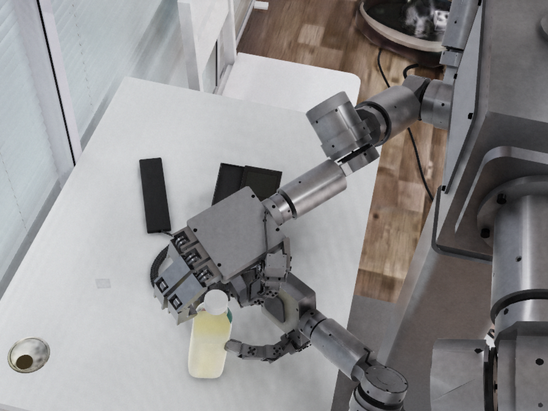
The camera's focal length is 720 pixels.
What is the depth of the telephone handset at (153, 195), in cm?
144.0
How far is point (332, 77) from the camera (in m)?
2.186
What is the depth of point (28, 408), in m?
1.151
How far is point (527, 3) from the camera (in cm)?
83.6
